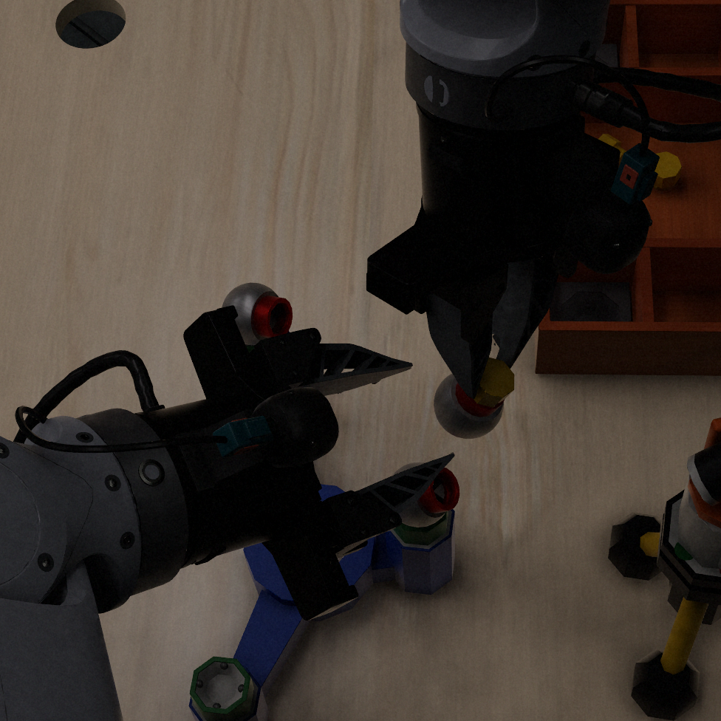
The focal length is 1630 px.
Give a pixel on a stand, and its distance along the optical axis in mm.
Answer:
(668,677), 864 mm

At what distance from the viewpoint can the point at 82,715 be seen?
0.528 meters

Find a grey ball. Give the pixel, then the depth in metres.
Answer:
[459, 411], 0.776 metres

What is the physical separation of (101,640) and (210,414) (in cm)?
13.8

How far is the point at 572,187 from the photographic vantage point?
652mm

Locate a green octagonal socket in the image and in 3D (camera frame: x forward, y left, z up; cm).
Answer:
(216,703), at (83.6, 7.4, -17.6)

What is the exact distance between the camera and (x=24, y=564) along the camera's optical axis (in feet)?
1.934

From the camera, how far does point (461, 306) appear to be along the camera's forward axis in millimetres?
700

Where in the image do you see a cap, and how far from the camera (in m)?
(496,391), 0.763 m

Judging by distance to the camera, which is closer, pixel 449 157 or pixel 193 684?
pixel 449 157

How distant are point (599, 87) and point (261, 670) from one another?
1.302 feet

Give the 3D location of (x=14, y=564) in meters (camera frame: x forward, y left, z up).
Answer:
(0.587, 0.125, -0.073)

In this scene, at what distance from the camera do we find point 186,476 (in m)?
0.659

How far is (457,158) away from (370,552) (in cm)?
31.2

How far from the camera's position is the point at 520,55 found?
0.616 metres

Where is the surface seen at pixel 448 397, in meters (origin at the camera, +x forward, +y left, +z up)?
(0.779, -0.042, -0.017)

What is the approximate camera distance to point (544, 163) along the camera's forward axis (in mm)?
655

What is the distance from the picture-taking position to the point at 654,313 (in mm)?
1005

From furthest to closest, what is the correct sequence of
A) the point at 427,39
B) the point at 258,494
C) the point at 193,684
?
1. the point at 193,684
2. the point at 258,494
3. the point at 427,39

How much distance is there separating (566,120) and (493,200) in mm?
44
